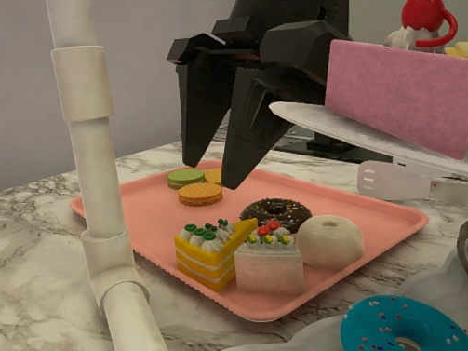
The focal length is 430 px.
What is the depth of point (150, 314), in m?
0.250
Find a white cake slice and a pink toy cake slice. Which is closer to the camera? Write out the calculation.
White cake slice: pixel (267, 265), depth ≈ 29.5 cm
Pink toy cake slice: pixel (391, 94), depth ≈ 14.6 cm
Compare the depths: 14.6 < 29.5
Closer to the camera: pink toy cake slice
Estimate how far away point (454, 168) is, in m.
0.104
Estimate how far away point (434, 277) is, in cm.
28.4
